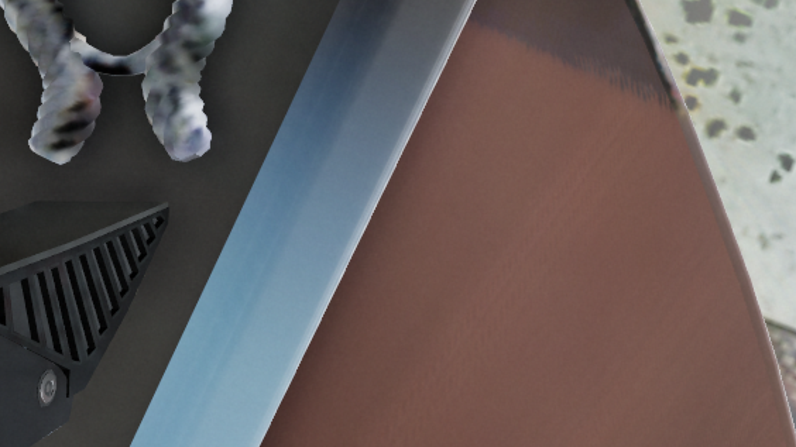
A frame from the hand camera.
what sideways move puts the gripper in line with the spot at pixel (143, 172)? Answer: The arm's lateral step to align the jaws with the spot at pixel (143, 172) is 0.3 centimetres right.
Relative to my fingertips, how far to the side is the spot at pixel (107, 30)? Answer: Taken left-right from the claw, the spot at pixel (107, 30) is located 0.4 centimetres left.
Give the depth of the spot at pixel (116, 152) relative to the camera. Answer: The spot at pixel (116, 152) has a depth from the camera of 21.0 centimetres.
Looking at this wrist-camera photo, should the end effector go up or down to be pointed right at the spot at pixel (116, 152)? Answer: To point right at the spot at pixel (116, 152), the image-frame shift for the gripper is down.
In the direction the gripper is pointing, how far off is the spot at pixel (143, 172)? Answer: The approach depth from the fingertips to the spot at pixel (143, 172) is about 0.8 centimetres.
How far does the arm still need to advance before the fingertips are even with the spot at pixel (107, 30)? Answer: Measured along the approach axis, the fingertips are short of the spot at pixel (107, 30) by 0.8 centimetres.
